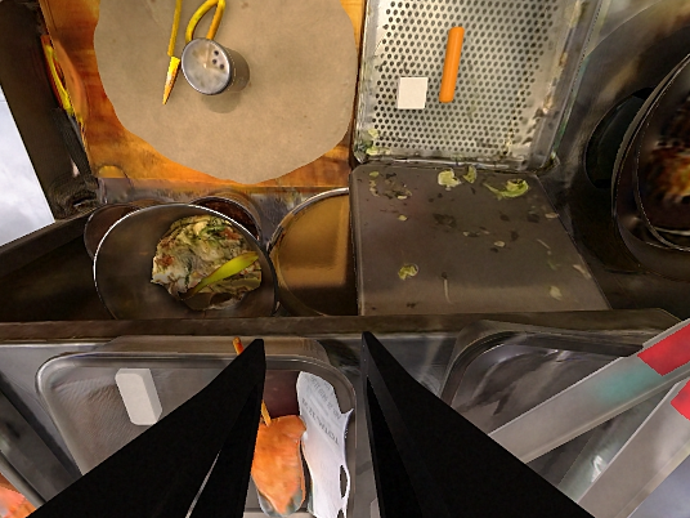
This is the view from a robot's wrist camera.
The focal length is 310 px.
### What is the Euclidean distance between the metal mixing bowl at x=117, y=262 and the light grey block at x=143, y=410? Roughly is fine. Reply in plain English.
The Euclidean distance from the metal mixing bowl at x=117, y=262 to the light grey block at x=143, y=410 measures 32 cm.

### What is the Euclidean distance between the point at x=173, y=132 and the point at x=286, y=14? Roughly is fine. Reply in plain English.
distance from the point at x=173, y=132 to the point at x=286, y=14 is roughly 27 cm

### Under 37 cm from the camera, the light grey block at x=143, y=410? Reply YES or NO.
YES

### In this picture, how far from the camera is the metal mixing bowl at x=117, y=262? Roughly is fine. Reply in plain English.
The camera is separated from the metal mixing bowl at x=117, y=262 by 47 cm.

### What's the z-distance of the point at x=170, y=246 from the camera? Roughly is fine. Reply in plain English.
As far as I can tell, the point at x=170, y=246 is 49 cm from the camera.

### Depth reading at the point at x=116, y=54? Roughly is fine. Reply in plain English.
The estimated depth of the point at x=116, y=54 from the camera is 43 cm.

### Is the camera closer to the point at x=286, y=14 than to the point at x=173, y=132? Reply YES or NO.
YES

